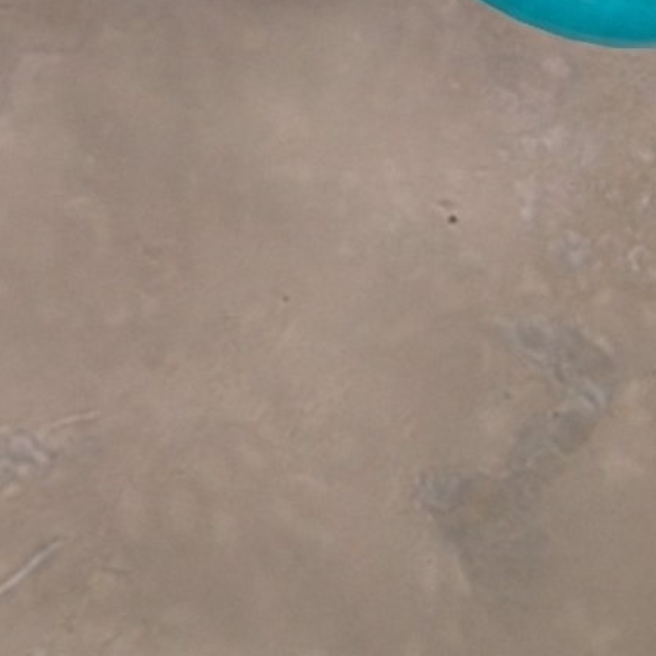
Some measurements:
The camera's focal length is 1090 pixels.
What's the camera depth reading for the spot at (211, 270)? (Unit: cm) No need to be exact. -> approx. 21 centimetres
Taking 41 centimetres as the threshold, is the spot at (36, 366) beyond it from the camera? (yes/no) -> no
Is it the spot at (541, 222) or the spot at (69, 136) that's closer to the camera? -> the spot at (69, 136)
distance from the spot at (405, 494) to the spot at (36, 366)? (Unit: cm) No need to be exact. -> approx. 8 centimetres
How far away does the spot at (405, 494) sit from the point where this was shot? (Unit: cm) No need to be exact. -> approx. 22 centimetres
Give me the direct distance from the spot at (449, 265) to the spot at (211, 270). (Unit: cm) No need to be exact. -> approx. 5 centimetres
